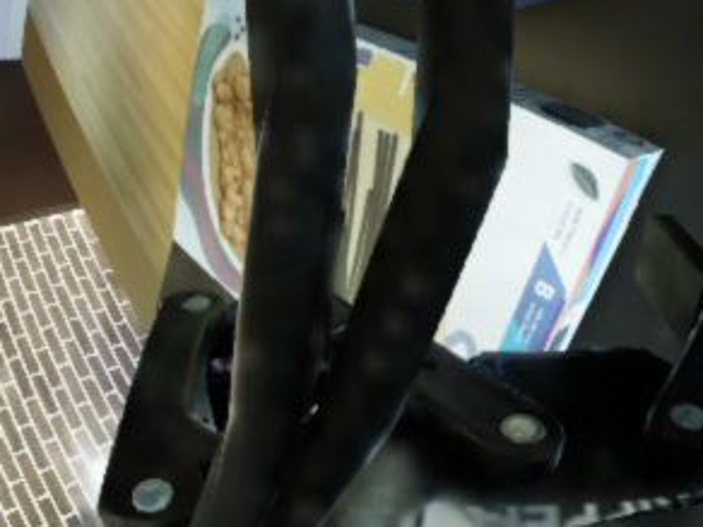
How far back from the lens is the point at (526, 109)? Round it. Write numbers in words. Twenty-three centimetres.
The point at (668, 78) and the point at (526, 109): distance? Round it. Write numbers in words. Seven centimetres.
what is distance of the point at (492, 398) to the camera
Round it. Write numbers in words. Eight centimetres.
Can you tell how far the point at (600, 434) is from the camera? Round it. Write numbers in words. Eight centimetres.
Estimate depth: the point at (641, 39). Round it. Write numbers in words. Twenty-two centimetres.
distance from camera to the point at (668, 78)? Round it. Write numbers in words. Twenty-two centimetres.
